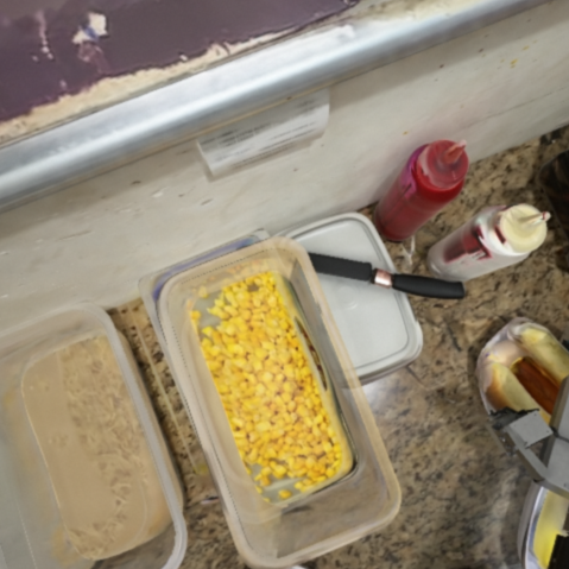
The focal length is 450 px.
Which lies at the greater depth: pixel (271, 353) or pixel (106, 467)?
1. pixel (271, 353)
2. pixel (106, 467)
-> 2.
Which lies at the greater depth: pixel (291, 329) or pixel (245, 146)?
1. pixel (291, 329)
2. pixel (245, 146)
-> 1.
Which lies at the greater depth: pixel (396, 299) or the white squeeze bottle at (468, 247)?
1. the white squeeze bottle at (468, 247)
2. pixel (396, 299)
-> 2.
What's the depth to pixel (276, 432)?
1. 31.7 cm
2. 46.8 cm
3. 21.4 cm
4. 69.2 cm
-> 2.
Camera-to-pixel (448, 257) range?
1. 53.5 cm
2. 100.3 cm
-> 1.
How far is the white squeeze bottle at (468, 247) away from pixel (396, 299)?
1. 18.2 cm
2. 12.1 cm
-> 2.
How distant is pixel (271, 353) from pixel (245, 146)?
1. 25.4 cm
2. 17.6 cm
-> 1.
